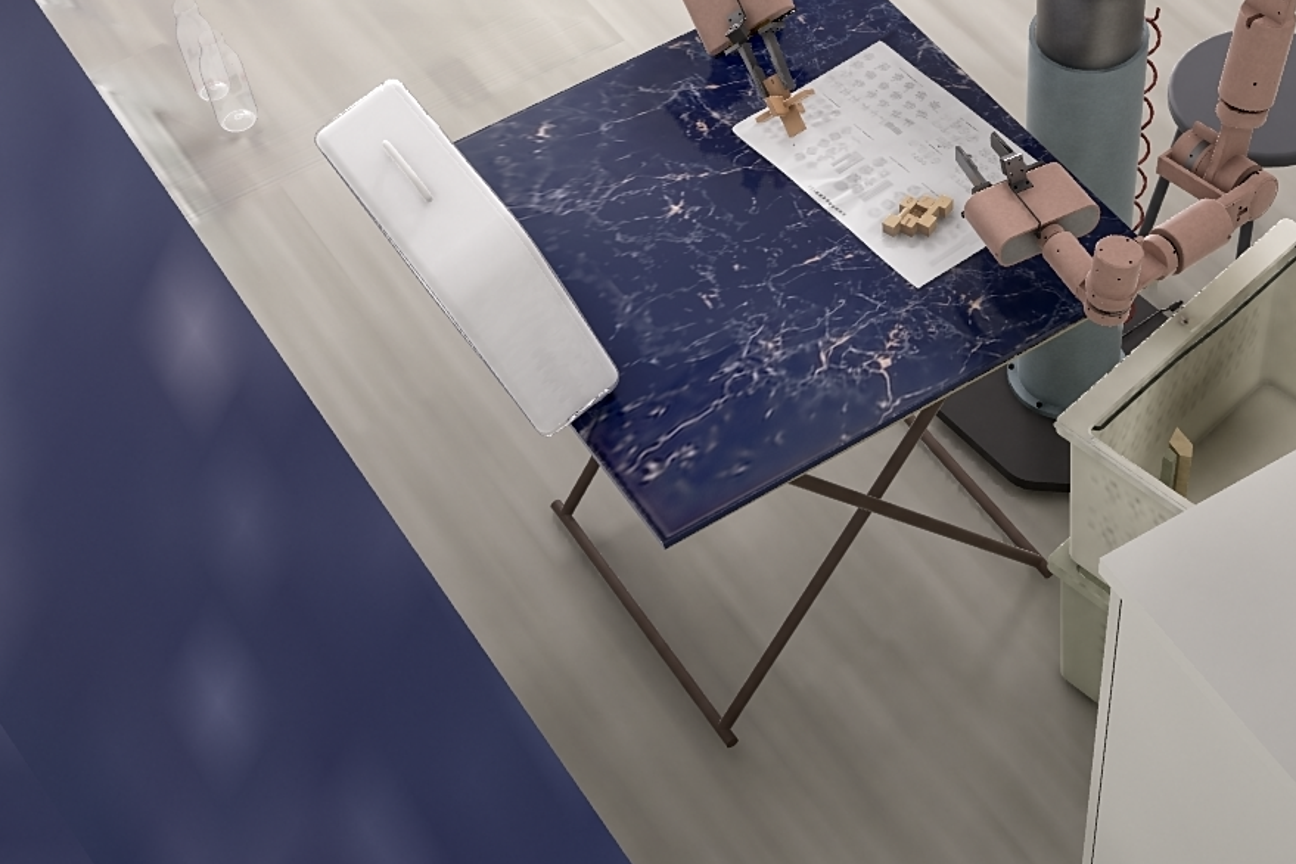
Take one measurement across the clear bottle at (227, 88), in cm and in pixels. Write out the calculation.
Real size ≈ 21.4 cm
Endpoints: (208, 29), (241, 131)
Size in pixels = √((241 - 208)² + (131 - 29)²) = 107 px
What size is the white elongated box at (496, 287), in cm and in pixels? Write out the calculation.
Real size ≈ 47.8 cm
Endpoints: (355, 103), (589, 408)
Size in pixels = √((589 - 355)² + (408 - 103)²) = 384 px
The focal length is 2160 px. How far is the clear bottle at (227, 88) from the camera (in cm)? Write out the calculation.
Depth = focal length × real size / size in pixels = 2160 × 21.4 / 107 = 432.0 cm
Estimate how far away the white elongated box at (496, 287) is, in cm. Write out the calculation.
Depth = focal length × real size / size in pixels = 2160 × 47.8 / 384 = 268.9 cm
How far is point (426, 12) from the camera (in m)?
4.510
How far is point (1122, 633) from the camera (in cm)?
219.6
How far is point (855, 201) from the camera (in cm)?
304.4
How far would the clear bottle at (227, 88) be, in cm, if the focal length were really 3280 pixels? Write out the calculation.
Depth = focal length × real size / size in pixels = 3280 × 21.4 / 107 = 656.0 cm
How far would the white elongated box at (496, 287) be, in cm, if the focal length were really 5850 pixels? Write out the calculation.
Depth = focal length × real size / size in pixels = 5850 × 47.8 / 384 = 728.2 cm
